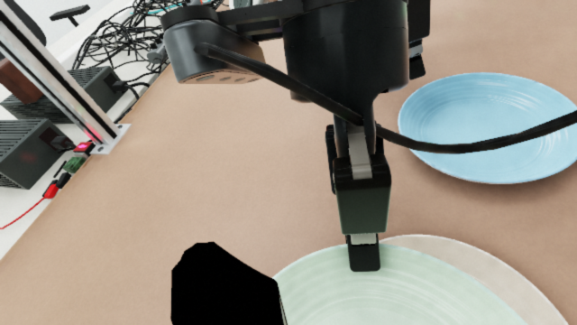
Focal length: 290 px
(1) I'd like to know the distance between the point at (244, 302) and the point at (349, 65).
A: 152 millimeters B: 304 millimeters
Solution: A
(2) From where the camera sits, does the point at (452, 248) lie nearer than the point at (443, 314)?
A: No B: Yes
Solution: A
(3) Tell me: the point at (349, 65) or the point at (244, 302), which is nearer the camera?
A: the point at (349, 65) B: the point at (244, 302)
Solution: B
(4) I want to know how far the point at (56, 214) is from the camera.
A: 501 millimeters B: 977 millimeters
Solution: A
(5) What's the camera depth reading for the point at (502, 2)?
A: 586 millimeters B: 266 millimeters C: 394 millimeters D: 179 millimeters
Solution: A
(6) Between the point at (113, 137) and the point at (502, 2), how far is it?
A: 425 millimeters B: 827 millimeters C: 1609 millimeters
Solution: B
